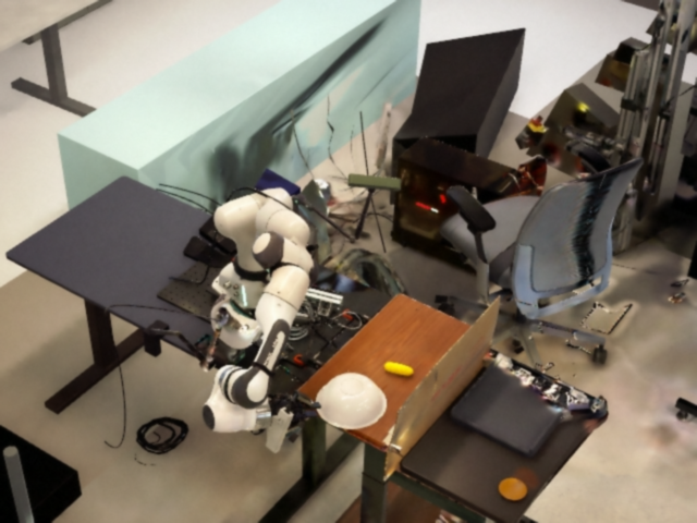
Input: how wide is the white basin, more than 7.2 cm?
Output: yes
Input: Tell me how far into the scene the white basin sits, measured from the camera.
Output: 335 cm
